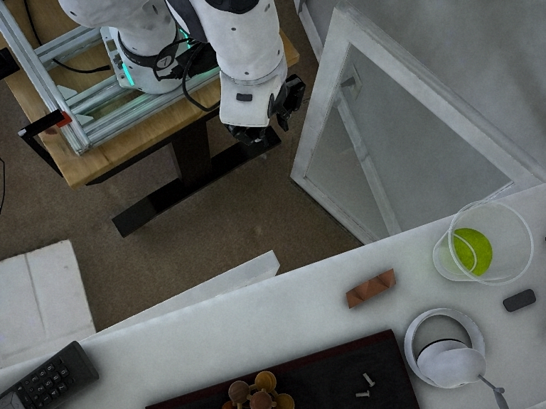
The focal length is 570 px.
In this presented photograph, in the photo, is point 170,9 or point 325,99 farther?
point 325,99

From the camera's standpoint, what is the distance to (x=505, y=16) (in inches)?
39.17

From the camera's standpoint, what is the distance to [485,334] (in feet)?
2.29

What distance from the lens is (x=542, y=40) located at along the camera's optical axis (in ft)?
3.04

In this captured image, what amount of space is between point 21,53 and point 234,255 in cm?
93.9

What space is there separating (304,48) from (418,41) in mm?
846

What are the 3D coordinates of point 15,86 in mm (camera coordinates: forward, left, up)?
(1271, 576, 264)

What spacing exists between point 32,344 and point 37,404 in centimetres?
130.5

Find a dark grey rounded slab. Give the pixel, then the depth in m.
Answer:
[519,298], 0.708 m

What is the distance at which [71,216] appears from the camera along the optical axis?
6.317 ft

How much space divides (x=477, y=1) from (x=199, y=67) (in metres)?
0.58

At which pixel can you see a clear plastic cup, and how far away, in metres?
[490,219], 0.656 metres

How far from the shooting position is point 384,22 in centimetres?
147.9

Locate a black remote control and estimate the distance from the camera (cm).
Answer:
[51,393], 62.5 cm

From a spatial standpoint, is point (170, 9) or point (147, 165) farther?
point (147, 165)

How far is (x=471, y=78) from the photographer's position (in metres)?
1.17

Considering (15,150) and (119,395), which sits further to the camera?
(15,150)

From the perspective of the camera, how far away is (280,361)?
67.7cm

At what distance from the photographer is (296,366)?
0.66 metres

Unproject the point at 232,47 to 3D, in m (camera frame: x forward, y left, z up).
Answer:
(0.655, 0.046, 0.181)
